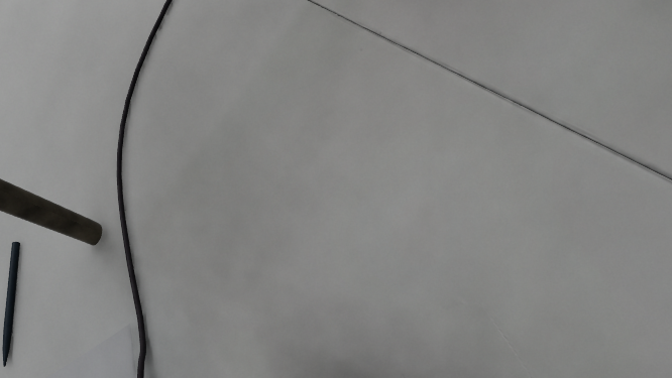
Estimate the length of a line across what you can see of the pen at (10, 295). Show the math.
Physical size ≈ 13.9 cm
Opposite edges: (4, 366), (16, 242)
Size in the image = √((16 - 4)² + (366 - 242)²) = 125 px
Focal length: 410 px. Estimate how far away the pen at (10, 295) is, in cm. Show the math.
Distance = focal length · physical size / size in the image = 410 · 13.9 / 125 = 45.6 cm
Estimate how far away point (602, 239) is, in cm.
17.6
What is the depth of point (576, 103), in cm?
19.5
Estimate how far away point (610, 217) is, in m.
0.176
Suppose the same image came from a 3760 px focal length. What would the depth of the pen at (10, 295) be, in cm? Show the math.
Distance = focal length · physical size / size in the image = 3760 · 13.9 / 125 = 418.1 cm
